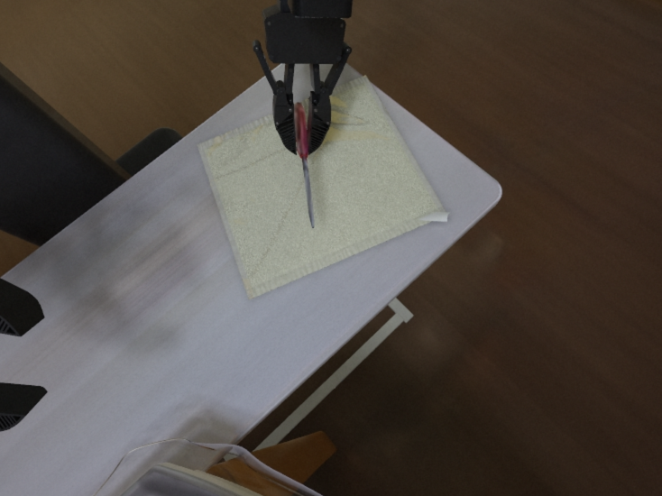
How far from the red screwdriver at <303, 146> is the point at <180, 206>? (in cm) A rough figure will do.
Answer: Somewhere around 20cm.
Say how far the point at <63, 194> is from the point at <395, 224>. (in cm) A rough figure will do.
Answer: I'd say 51cm.
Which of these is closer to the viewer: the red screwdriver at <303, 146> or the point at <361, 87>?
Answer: The red screwdriver at <303, 146> sits closer.
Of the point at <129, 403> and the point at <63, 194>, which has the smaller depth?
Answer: Looks like the point at <129, 403>.
